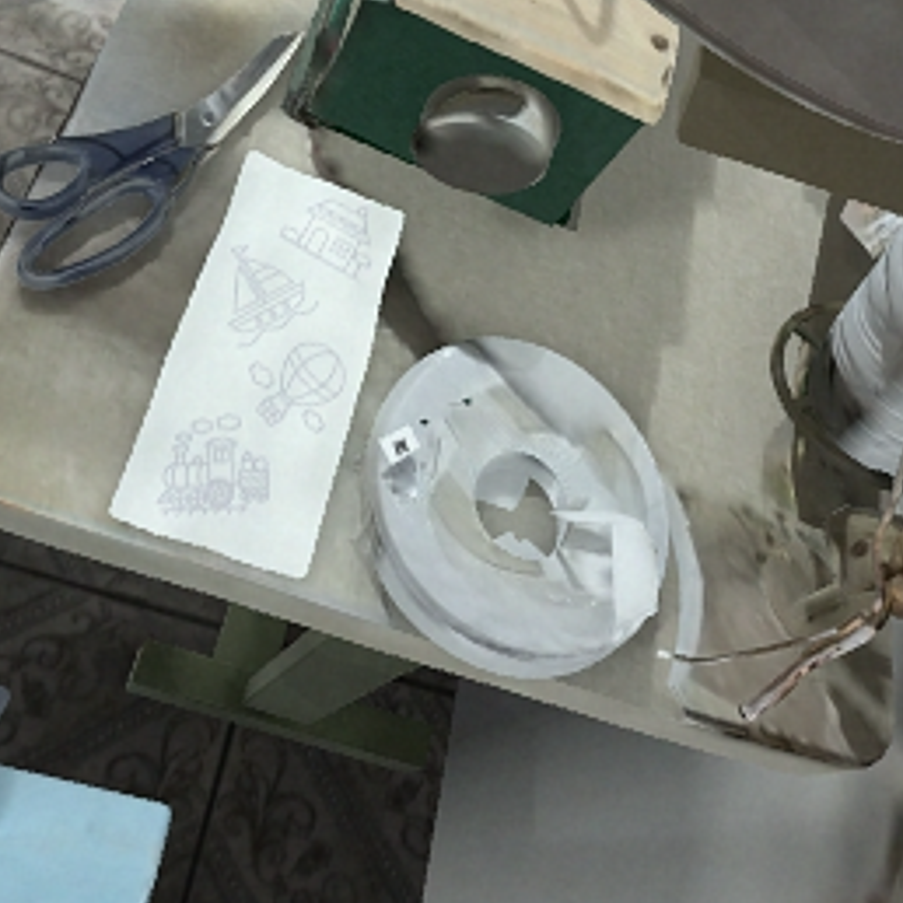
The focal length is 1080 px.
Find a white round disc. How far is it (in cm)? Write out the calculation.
Location: (512, 390)
Opposite edges: (392, 390), (634, 633)
Size in the image = √((634 - 392)² + (633 - 390)²) = 343 px
True size ≈ 16.2 cm
Depth = focal length · true size / size in the image = 1080 · 16.2 / 343 = 51.0 cm
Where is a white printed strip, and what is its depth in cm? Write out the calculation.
Location: (239, 351)
Opposite edges: (178, 332), (356, 399)
Size in the image = √((356 - 178)² + (399 - 332)²) = 190 px
True size ≈ 9.3 cm
Depth = focal length · true size / size in the image = 1080 · 9.3 / 190 = 52.9 cm
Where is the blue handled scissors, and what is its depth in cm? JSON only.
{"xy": [211, 117], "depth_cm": 57.9}
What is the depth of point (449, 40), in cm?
52.3
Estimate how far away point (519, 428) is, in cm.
54.8
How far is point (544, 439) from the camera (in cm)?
55.3
